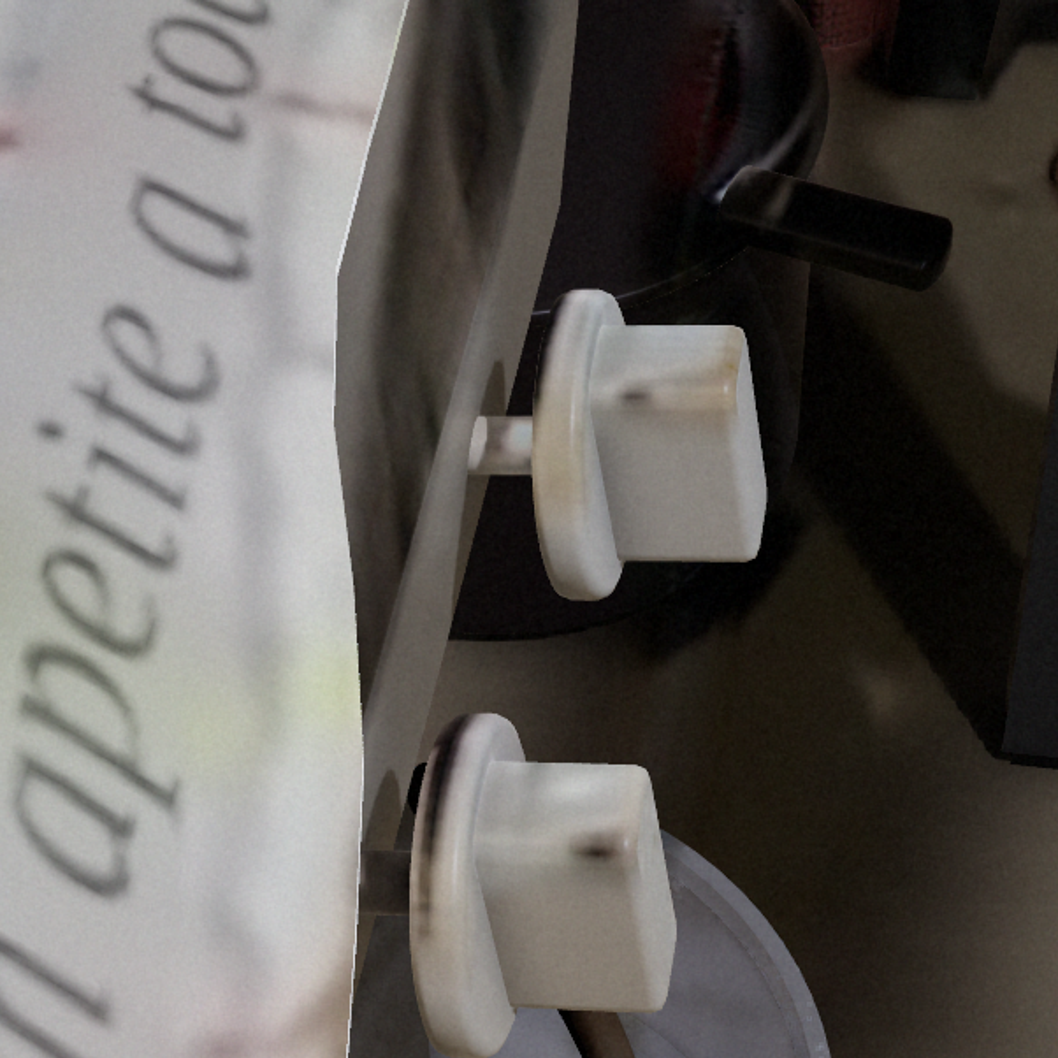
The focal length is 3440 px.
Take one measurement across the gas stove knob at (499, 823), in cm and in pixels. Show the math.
Real size ≈ 3.4 cm
Endpoints: (480, 713), (532, 1008)
Size in pixels = √((532 - 480)² + (1008 - 713)²) = 300 px
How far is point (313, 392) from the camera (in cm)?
29.4
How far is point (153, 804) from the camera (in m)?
0.267
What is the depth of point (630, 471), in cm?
40.5
